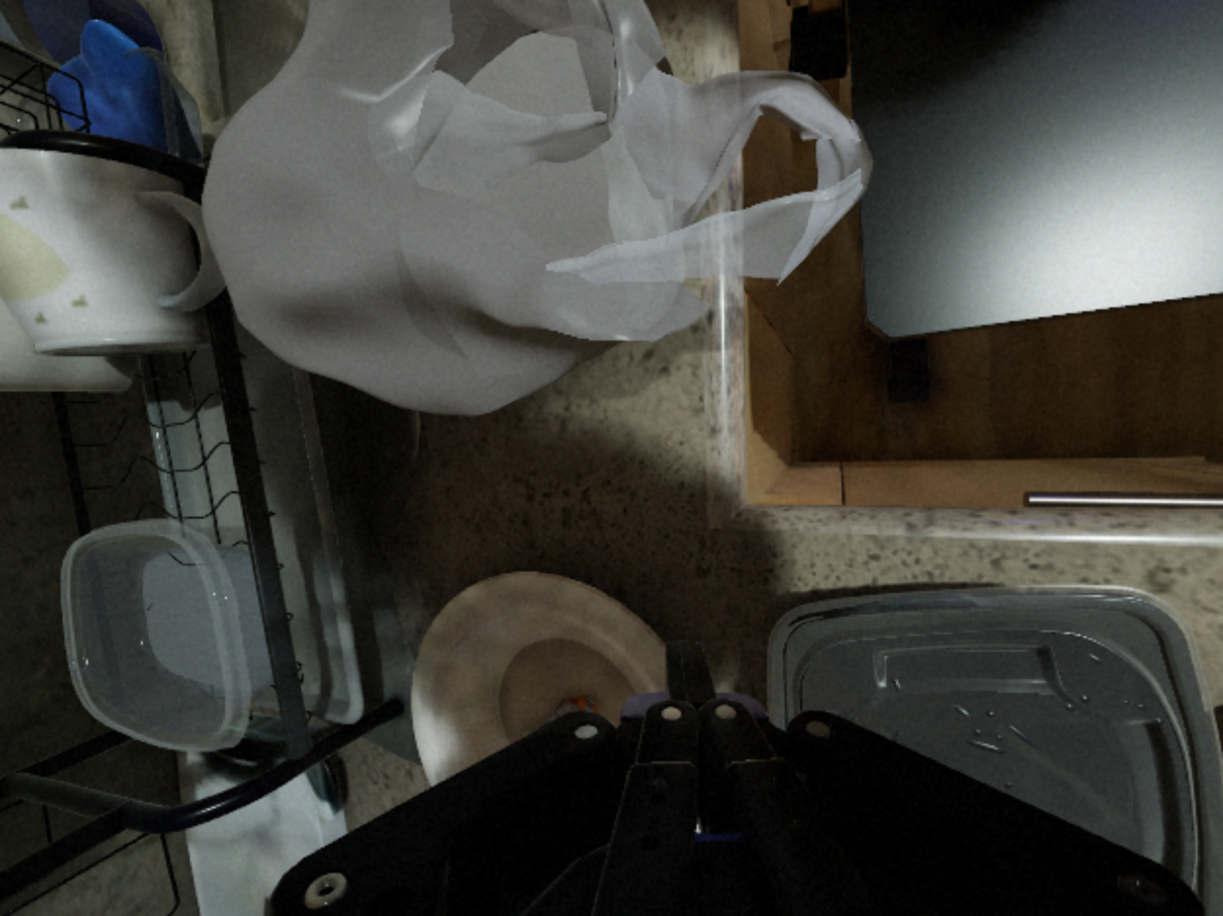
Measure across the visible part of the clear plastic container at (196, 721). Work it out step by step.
True size ~ 16.2 cm
Edge pixels: (143, 520), (185, 751)
Apparent size = sqrt((185 - 143)**2 + (751 - 520)**2) = 235 px
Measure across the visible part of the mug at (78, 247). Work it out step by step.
True size ~ 11.7 cm
Edge pixels: (78, 155), (78, 356)
Apparent size = 356 - 155 = 201 px
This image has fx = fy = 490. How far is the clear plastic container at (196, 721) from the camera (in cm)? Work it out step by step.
Depth = focal length * true size / apparent size = 490 * 16.2 / 235 = 33.8 cm
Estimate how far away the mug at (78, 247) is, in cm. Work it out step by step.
Depth = focal length * true size / apparent size = 490 * 11.7 / 201 = 28.5 cm
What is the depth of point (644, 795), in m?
0.078
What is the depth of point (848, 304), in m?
1.045
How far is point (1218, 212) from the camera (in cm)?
22.0
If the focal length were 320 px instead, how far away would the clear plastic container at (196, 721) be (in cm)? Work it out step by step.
Depth = focal length * true size / apparent size = 320 * 16.2 / 235 = 22.1 cm
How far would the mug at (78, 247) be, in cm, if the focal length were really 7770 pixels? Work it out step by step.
Depth = focal length * true size / apparent size = 7770 * 11.7 / 201 = 452.3 cm
